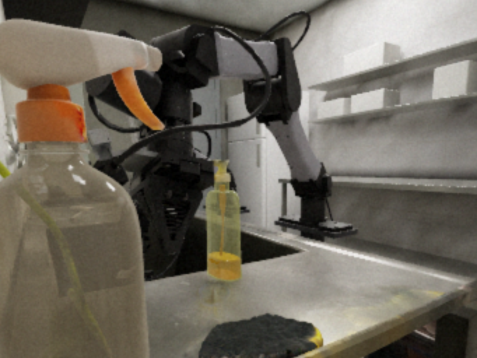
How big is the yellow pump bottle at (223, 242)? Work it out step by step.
True size ≈ 14.4 cm
Edge pixels: (222, 181), (224, 280)
Size in pixels = √((224 - 222)² + (280 - 181)²) = 99 px
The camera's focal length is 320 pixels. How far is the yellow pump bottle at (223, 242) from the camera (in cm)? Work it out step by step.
Depth = focal length × true size / size in pixels = 320 × 14.4 / 99 = 46.5 cm
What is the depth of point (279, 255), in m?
0.70
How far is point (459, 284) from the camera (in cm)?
43.5
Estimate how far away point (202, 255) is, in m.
0.99
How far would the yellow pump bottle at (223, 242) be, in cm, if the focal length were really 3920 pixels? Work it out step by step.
Depth = focal length × true size / size in pixels = 3920 × 14.4 / 99 = 570.2 cm
